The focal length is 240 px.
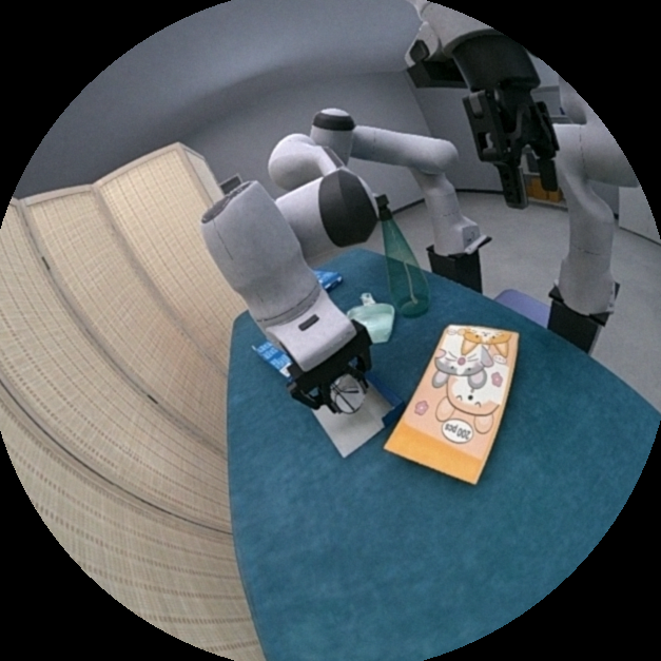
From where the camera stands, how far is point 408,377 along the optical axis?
17.25 inches

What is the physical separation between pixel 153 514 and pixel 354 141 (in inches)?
38.42

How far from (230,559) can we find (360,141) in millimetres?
1097

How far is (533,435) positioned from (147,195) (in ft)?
4.799

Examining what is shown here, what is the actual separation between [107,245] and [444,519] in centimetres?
125.3

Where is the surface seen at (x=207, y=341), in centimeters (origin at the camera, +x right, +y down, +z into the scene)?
(-61.0, 5.2, 106.3)

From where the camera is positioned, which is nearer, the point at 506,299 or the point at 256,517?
the point at 256,517

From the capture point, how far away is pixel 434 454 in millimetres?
242

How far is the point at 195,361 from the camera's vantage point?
0.966 meters

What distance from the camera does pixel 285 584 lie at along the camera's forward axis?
0.205 m

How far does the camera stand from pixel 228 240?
0.185m

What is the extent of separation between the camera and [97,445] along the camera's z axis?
26.3 cm

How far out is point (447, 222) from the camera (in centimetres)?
64.8

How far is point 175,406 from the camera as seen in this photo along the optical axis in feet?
2.410

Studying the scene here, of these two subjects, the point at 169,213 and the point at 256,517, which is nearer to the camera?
the point at 256,517

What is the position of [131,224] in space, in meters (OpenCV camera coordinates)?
(-0.871, -0.466, 0.702)

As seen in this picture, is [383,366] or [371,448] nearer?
[371,448]
